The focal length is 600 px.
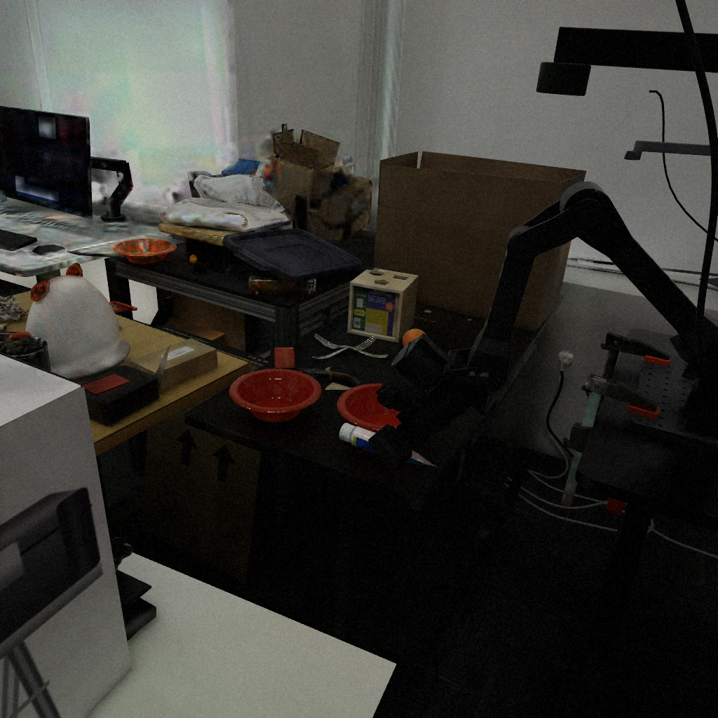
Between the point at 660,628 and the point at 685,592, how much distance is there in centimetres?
19.7

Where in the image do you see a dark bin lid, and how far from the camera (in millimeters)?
(253, 248), 1607 millimeters

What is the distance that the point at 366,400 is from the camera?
1190mm

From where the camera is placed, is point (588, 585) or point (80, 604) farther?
point (588, 585)

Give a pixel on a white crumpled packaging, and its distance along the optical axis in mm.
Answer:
[245, 191], 1736 mm

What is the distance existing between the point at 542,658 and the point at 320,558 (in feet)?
2.321

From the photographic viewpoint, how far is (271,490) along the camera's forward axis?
2.110 m

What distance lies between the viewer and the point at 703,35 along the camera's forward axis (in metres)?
0.347

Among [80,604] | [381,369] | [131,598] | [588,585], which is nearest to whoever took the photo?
[80,604]

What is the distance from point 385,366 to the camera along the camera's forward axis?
139.5 cm

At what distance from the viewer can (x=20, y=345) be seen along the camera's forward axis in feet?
3.491

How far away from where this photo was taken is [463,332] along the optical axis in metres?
1.603

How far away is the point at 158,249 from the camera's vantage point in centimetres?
181.6

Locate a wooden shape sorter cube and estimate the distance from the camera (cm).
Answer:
(381, 314), 151.3 cm

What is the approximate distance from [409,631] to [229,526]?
0.574 meters

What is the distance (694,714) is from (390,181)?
1.551 meters

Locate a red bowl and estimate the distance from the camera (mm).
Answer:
[266, 396], 1226 mm

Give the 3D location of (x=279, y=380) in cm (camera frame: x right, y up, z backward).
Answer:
(-16.4, -4.4, -123.4)

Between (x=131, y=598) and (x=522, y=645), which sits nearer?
(x=131, y=598)

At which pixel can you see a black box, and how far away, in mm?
(118,393), 1073 mm

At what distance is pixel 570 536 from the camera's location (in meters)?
1.992

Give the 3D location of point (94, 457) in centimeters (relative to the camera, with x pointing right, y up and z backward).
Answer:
(-27.5, -10.2, -62.4)

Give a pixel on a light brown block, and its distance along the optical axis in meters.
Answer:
(171, 365), 1.188 meters
